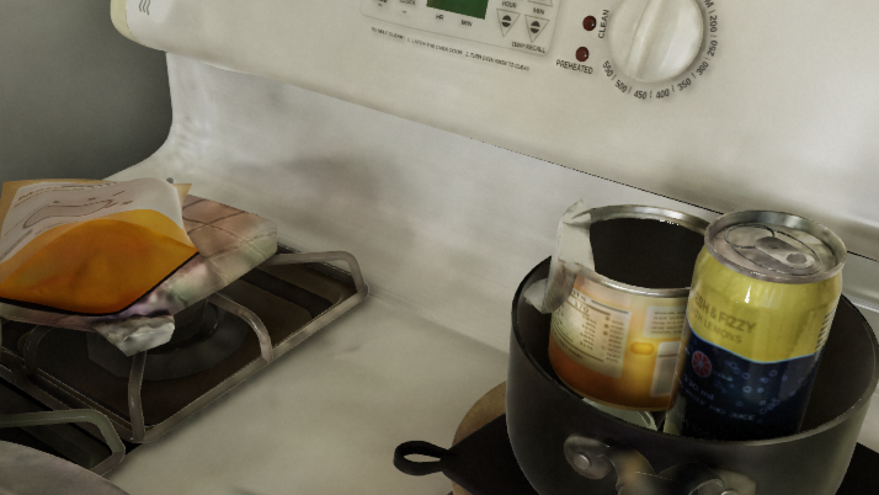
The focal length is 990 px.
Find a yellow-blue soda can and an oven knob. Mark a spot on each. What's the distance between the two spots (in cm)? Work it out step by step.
Yellow-blue soda can: pixel (781, 267), depth ≈ 37.8 cm
Oven knob: pixel (658, 21), depth ≈ 53.5 cm
Gap in the image plane ≈ 14.4 cm
Depth gap = 53.5 − 37.8 = 15.7 cm
Straight-line distance = √(gap in the image plane² + depth gap²) = √(14.4² + 15.7²) = 21.3 cm
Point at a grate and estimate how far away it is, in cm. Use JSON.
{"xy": [310, 329], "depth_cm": 68.4}
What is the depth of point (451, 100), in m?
0.643
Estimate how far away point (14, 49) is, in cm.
78.4
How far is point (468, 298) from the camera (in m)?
0.726
